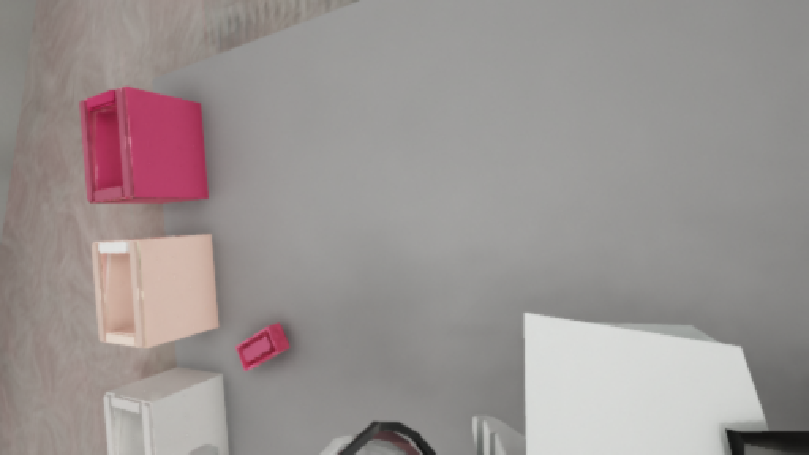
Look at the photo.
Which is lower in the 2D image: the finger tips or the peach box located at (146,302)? the finger tips
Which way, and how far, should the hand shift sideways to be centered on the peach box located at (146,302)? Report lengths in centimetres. 15.3 cm left
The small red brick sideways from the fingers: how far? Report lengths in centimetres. 8.3 cm left
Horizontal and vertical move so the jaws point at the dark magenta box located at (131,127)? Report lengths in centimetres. 16.0 cm left, 11.5 cm up
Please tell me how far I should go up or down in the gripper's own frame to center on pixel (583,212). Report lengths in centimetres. 6.9 cm up
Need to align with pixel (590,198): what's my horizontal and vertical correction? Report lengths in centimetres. 6.7 cm right, 7.5 cm up
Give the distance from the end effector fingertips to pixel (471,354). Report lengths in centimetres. 6.1 cm
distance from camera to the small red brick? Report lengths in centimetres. 24.7 cm
